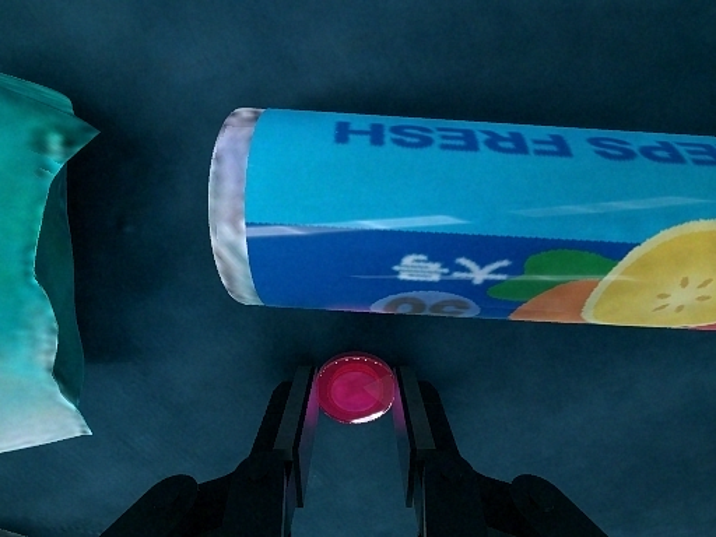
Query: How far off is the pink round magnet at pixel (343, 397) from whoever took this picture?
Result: 116 mm
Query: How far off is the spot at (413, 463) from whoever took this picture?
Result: 84 mm
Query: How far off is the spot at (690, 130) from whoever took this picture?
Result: 93 mm
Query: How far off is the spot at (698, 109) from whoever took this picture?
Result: 91 mm
